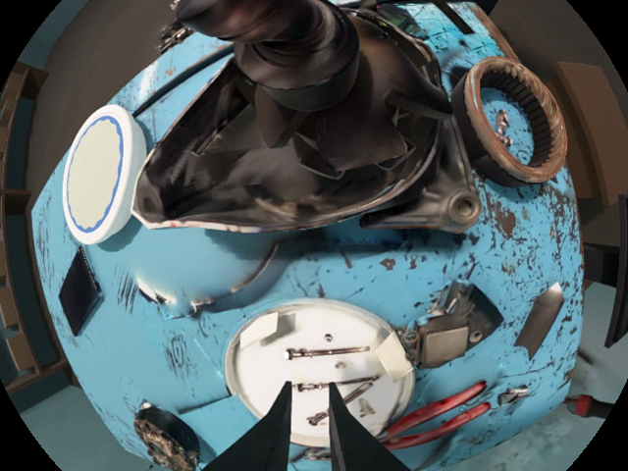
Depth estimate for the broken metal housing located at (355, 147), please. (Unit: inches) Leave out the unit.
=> 3
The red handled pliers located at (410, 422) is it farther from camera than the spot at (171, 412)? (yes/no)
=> No
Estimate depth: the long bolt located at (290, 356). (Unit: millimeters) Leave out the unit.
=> 173
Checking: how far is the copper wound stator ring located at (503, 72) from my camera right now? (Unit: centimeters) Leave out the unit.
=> 11
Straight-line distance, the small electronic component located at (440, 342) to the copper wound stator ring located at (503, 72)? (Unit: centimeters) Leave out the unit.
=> 22
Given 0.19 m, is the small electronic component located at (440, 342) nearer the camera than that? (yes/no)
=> Yes
